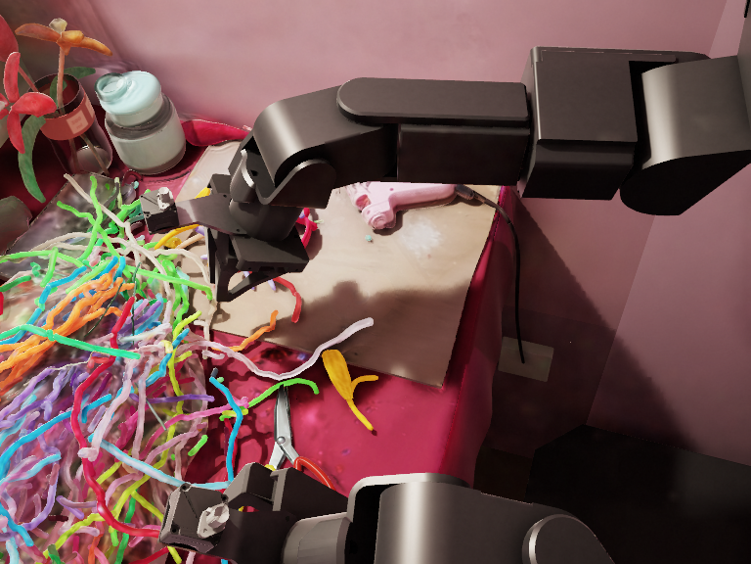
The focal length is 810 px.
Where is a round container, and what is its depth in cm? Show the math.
Position in the image: (136, 153)
Edges: (115, 148), (181, 125)
Size in pixels = sqrt((181 - 115)**2 + (148 - 125)**2) = 70 px
Real size ~ 7.9 cm
Depth = focal length * real size / size in pixels = 810 * 7.9 / 70 = 91.4 cm
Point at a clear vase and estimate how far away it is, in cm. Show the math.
Position in the image: (63, 130)
Edges: (48, 140), (95, 117)
Size in pixels = sqrt((95 - 48)**2 + (140 - 117)**2) = 52 px
Real size ~ 5.7 cm
Depth = focal length * real size / size in pixels = 810 * 5.7 / 52 = 88.8 cm
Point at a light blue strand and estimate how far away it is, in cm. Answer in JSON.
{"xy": [148, 467], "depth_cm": 63.4}
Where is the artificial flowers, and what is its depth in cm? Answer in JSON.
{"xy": [28, 100], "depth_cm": 78.8}
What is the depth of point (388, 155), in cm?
66.1
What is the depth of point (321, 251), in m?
0.866
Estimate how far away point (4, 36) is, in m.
0.803
